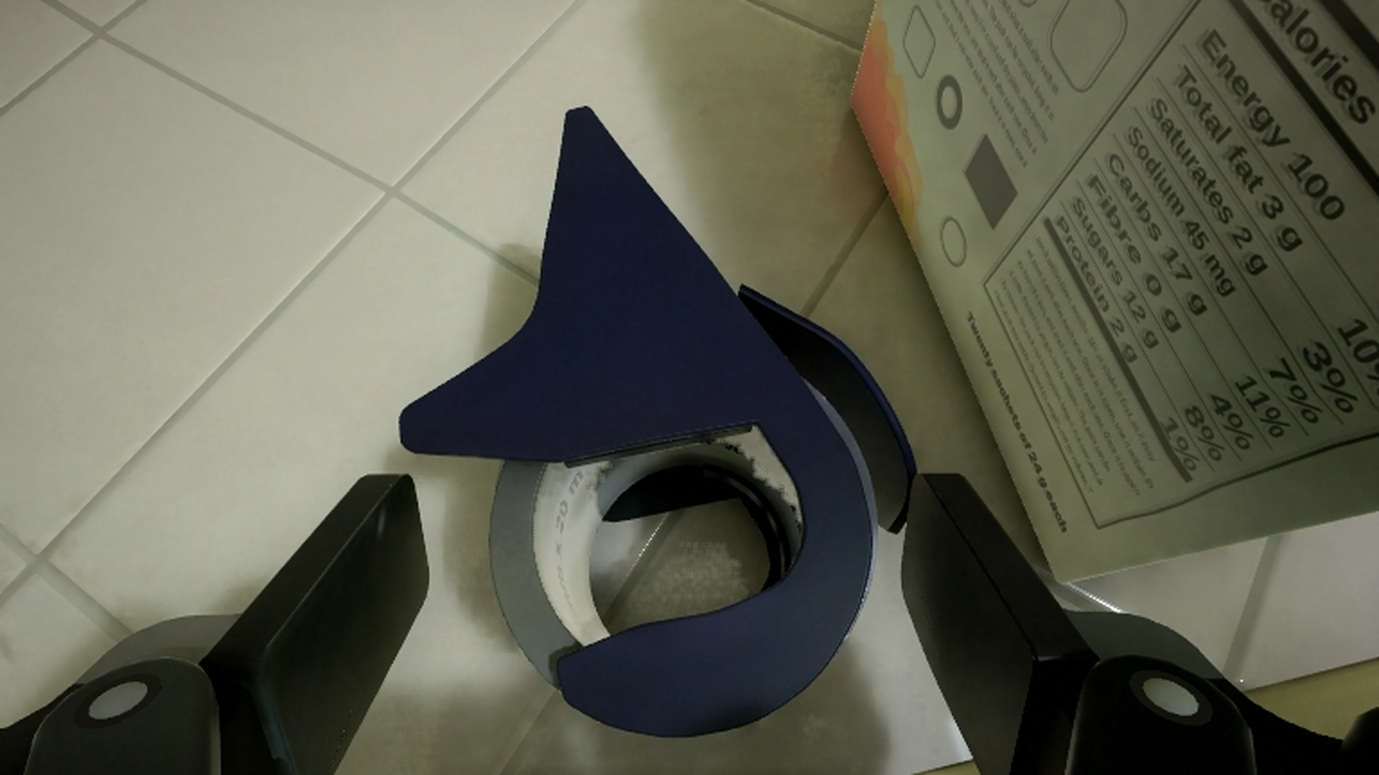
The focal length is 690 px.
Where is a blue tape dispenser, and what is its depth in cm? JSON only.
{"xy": [645, 400], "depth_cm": 9.4}
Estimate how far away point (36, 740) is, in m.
0.05
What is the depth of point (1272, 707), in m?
0.13
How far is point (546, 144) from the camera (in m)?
0.18
